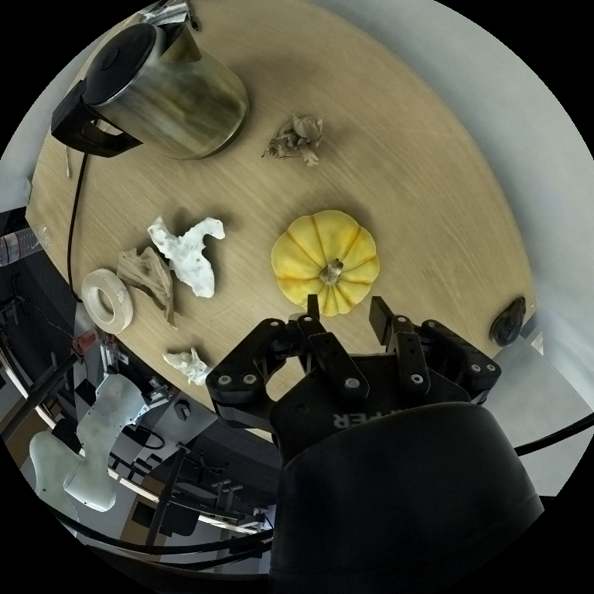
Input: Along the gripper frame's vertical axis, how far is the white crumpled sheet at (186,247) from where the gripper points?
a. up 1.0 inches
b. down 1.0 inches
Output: a. up 1.0 inches
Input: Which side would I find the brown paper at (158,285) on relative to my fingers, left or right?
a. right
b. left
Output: b. left
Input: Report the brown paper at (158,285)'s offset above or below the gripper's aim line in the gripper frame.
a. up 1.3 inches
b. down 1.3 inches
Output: b. down 1.3 inches
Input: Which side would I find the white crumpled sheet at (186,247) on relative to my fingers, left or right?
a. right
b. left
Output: b. left
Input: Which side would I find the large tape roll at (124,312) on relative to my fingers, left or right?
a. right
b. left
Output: b. left
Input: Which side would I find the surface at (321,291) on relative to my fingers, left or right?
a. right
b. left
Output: b. left
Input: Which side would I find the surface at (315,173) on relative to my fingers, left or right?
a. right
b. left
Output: b. left
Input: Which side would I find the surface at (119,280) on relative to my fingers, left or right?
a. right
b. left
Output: b. left
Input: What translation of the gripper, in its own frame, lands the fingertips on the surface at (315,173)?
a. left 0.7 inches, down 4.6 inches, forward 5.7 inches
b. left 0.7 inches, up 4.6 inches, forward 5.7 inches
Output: b. left 0.7 inches, up 4.6 inches, forward 5.7 inches
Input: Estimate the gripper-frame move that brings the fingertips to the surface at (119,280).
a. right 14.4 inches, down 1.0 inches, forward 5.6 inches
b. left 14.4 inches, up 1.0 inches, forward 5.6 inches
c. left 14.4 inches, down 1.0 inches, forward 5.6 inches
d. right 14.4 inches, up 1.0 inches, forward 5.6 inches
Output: c. left 14.4 inches, down 1.0 inches, forward 5.6 inches
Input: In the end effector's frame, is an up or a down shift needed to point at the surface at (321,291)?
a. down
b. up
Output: a. down
